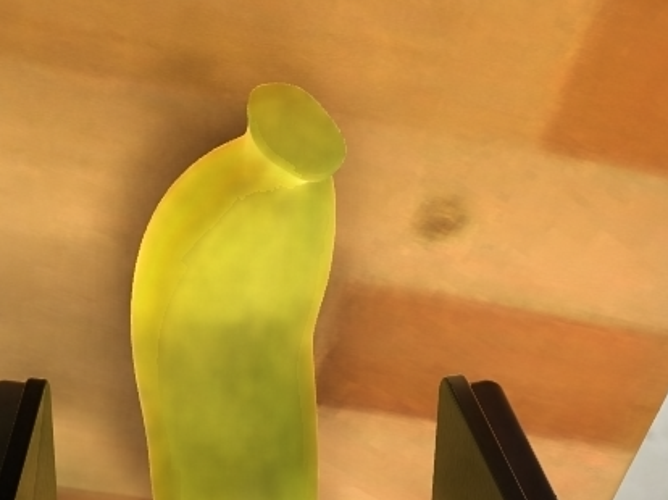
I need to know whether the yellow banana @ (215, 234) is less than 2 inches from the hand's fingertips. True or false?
True.

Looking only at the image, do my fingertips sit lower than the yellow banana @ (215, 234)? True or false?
True.

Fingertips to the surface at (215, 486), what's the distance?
1.3 inches.

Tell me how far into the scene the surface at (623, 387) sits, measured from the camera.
7.8 inches.

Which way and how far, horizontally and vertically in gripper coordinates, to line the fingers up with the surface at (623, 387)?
2.9 inches right, then 1.1 inches down.

